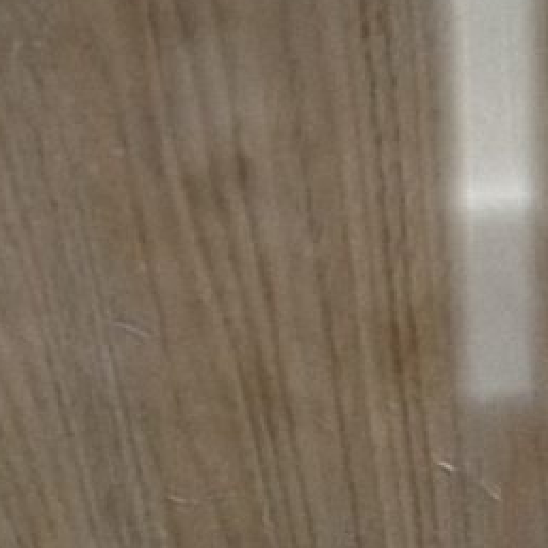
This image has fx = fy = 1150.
- the point at (58, 372) camera distance: 30.8 centimeters
- farther object (the point at (457, 346) | the point at (293, 58)): the point at (457, 346)
- the point at (41, 148) depth (from camera): 27.5 centimeters
- lens-to-point at (295, 401) distance: 31.5 centimeters
- range to the point at (310, 455): 32.4 centimeters
- the point at (534, 295) observed depth: 30.0 centimeters
- the point at (58, 372) ↔ the point at (41, 148) distance: 6.5 centimeters
